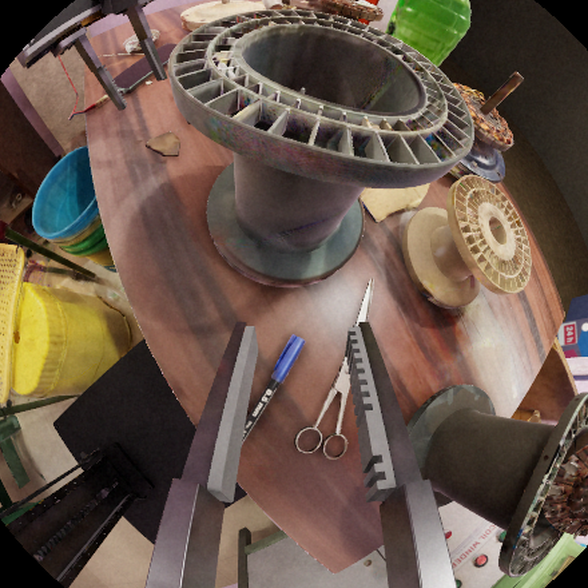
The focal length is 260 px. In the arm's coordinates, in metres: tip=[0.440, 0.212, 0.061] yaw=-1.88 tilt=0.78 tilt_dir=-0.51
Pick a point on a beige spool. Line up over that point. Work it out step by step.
Beige spool: pixel (445, 277)
Going straight down, the gripper lands at: (273, 343)
Error right in the picture: about 0.184 m
Error up in the picture: about 0.068 m
Picture right, in the arm's axes = (cos(yaw), sin(yaw)) = (cos(-1.88), sin(-1.88)) = (-0.304, -0.953)
Picture up, in the arm's axes = (-sin(yaw), cos(yaw)) = (0.953, -0.304)
Move = error right * picture right + error up * picture up = 0.184 * (-0.304, -0.953) + 0.068 * (0.953, -0.304) = (0.009, -0.196) m
Target = tip + move = (0.440, 0.212) + (0.009, -0.196) = (0.449, 0.016) m
Length of the move = sqrt(0.009^2 + (-0.196)^2) = 0.196 m
Lined up before the move (within 0.02 m)? 0.196 >= 0.02, so no
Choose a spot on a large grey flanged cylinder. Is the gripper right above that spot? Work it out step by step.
Large grey flanged cylinder: pixel (293, 205)
Going straight down, the gripper lands at: (273, 343)
Error right in the picture: about 0.003 m
Error up in the picture: about 0.080 m
Picture right, in the arm's axes = (cos(yaw), sin(yaw)) = (cos(-1.88), sin(-1.88)) = (-0.304, -0.953)
Picture up, in the arm's axes = (-sin(yaw), cos(yaw)) = (0.953, -0.304)
Move = error right * picture right + error up * picture up = 0.003 * (-0.304, -0.953) + 0.080 * (0.953, -0.304) = (0.075, -0.027) m
Target = tip + move = (0.440, 0.212) + (0.075, -0.027) = (0.515, 0.185) m
Length of the move = sqrt(0.075^2 + (-0.027)^2) = 0.080 m
Lined up (within 0.02 m)? 0.080 >= 0.02, so no
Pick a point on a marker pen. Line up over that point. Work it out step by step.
Marker pen: pixel (266, 394)
Going straight down, the gripper lands at: (273, 343)
Error right in the picture: about -0.006 m
Error up in the picture: about -0.044 m
Picture right, in the arm's axes = (cos(yaw), sin(yaw)) = (cos(-1.88), sin(-1.88)) = (-0.304, -0.953)
Picture up, in the arm's axes = (-sin(yaw), cos(yaw)) = (0.953, -0.304)
Move = error right * picture right + error up * picture up = -0.006 * (-0.304, -0.953) + (-0.044) * (0.953, -0.304) = (-0.040, 0.019) m
Target = tip + move = (0.440, 0.212) + (-0.040, 0.019) = (0.400, 0.231) m
Length of the move = sqrt((-0.040)^2 + 0.019^2) = 0.044 m
Lined up before the move (within 0.02 m)? 0.044 >= 0.02, so no
